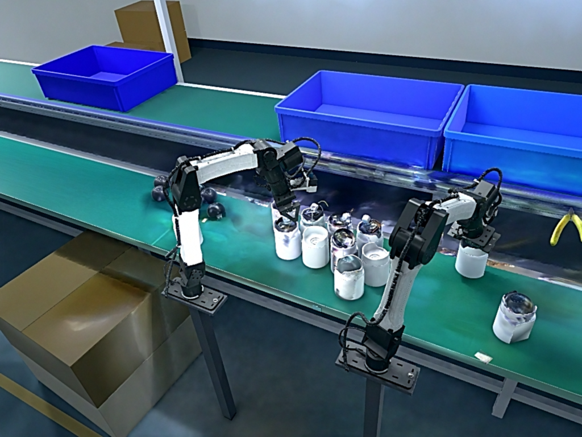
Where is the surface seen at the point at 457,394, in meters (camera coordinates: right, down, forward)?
(0.720, 0.759, 1.886)

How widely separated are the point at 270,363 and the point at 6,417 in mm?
1201

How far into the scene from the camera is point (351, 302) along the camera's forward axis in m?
1.363

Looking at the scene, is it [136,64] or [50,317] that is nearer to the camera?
[50,317]

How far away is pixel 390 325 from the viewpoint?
1.055 m

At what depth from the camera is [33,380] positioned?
209.4 centimetres

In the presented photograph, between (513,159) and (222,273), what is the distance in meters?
1.006

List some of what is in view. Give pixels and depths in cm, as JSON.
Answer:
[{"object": "cardboard box", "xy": [133, 400], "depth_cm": 181.4}, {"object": "white housing", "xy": [319, 254], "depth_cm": 145.6}]

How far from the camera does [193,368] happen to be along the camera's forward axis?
2.082 metres

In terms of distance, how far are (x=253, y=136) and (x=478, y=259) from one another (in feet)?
3.142

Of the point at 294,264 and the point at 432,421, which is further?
the point at 432,421

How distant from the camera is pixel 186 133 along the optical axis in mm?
1861

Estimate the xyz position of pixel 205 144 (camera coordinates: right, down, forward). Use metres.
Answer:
(-0.360, -0.312, 1.834)

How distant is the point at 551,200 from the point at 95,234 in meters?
1.862

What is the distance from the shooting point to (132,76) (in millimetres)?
2014

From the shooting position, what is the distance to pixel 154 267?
184.6cm

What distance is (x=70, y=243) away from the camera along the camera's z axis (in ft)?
6.614

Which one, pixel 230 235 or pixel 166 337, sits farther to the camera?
pixel 166 337
